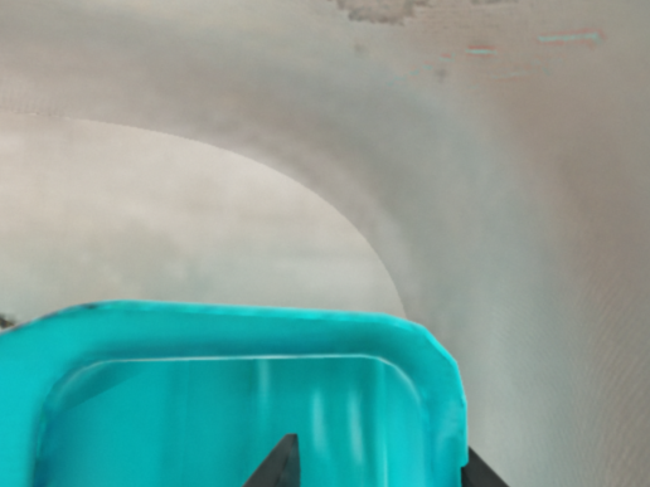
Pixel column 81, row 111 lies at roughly fourteen centimetres from the camera.
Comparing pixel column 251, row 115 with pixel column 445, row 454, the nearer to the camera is pixel column 445, row 454.
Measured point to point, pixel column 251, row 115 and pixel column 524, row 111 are nine centimetres apart.
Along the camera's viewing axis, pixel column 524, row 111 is ten centimetres out.
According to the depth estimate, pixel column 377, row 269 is fourteen centimetres from the camera.
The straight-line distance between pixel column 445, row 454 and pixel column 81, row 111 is fifteen centimetres.
